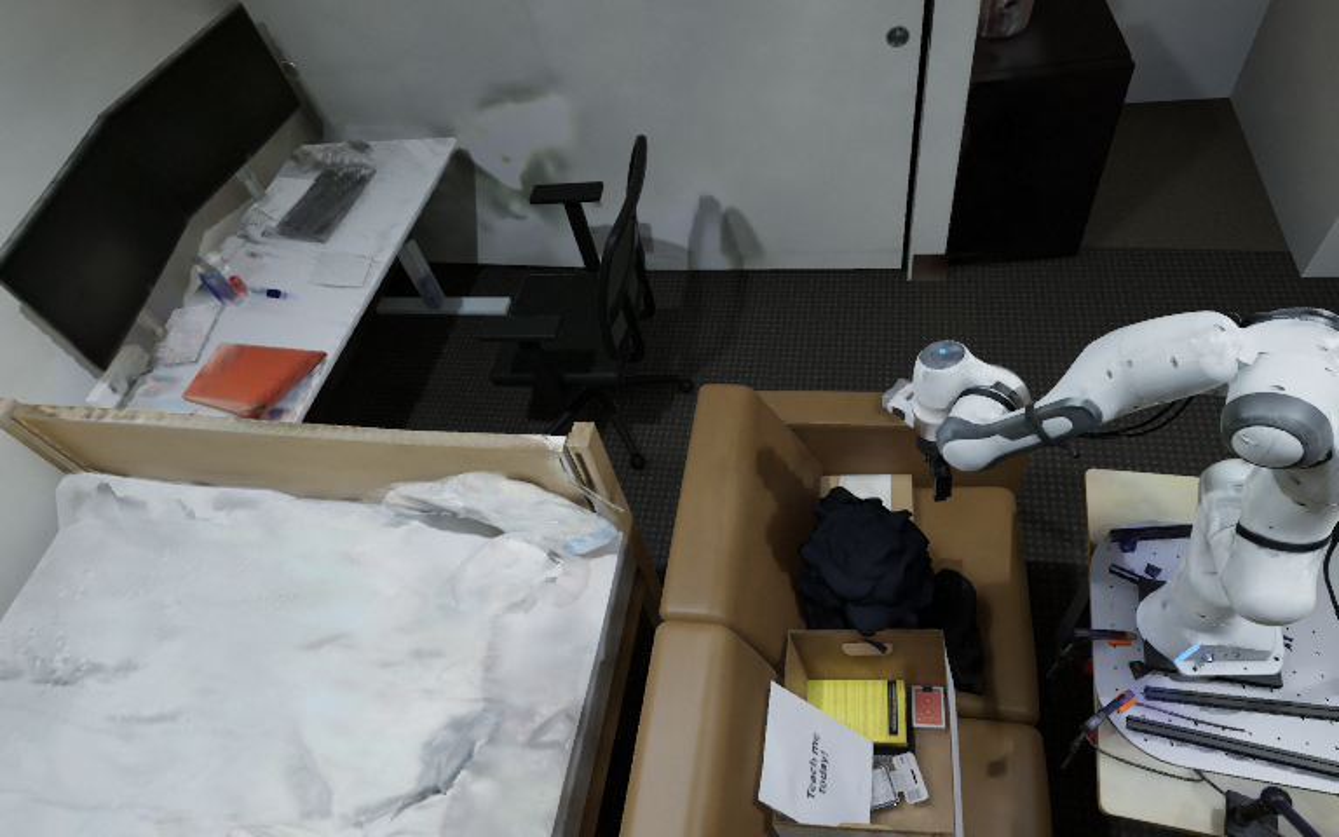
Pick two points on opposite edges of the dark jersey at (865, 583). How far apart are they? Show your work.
True size ≈ 28.8 cm
Endpoints: (865, 498), (865, 636)
Size in pixels = 636 − 498 = 138 px
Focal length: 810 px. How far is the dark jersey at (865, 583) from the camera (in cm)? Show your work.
Depth = focal length × true size ÷ size in pixels = 810 × 28.8 ÷ 138 = 169.0 cm
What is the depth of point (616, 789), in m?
2.225
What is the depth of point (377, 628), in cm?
187.3
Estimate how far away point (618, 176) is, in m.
3.031
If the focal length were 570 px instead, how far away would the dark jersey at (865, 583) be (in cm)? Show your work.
Depth = focal length × true size ÷ size in pixels = 570 × 28.8 ÷ 138 = 119.0 cm
